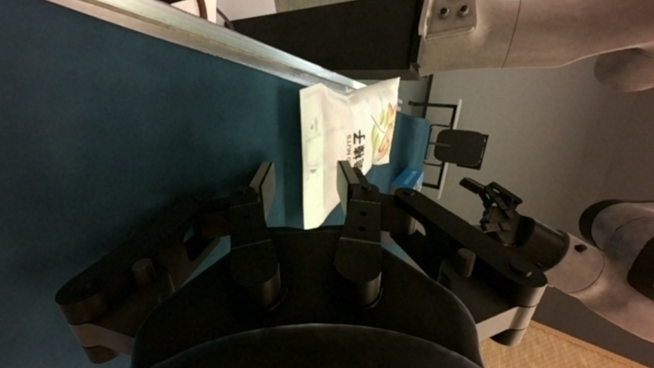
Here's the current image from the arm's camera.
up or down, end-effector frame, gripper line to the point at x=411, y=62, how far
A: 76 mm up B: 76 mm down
A
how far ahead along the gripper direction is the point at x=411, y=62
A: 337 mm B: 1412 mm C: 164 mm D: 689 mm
A
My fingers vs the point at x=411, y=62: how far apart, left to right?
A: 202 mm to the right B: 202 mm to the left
A
